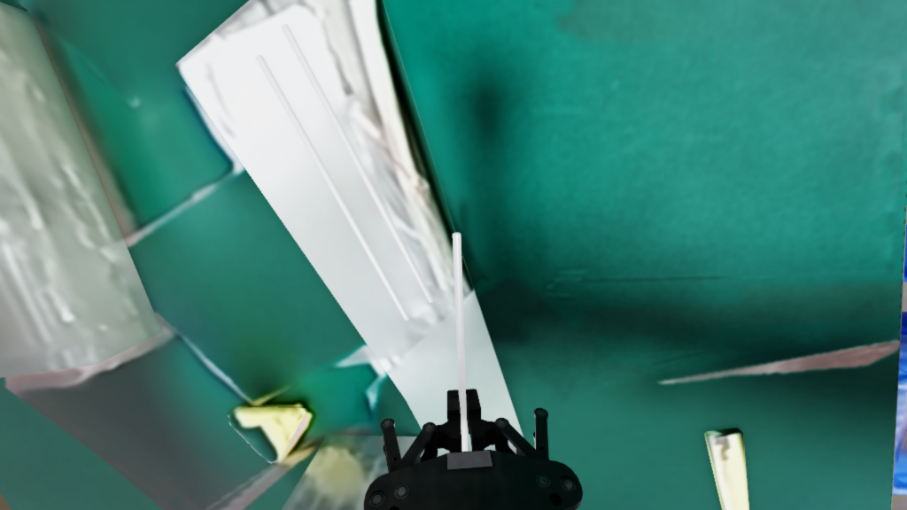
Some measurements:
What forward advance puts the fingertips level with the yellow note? 8 cm
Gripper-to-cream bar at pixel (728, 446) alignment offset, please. right by 22 cm, then down by 8 cm
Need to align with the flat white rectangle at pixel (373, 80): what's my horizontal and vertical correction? left by 6 cm, then up by 21 cm
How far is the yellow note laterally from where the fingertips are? left by 18 cm
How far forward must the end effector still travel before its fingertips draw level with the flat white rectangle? 6 cm
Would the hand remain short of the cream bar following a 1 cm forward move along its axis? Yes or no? yes
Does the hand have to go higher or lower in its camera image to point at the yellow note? down
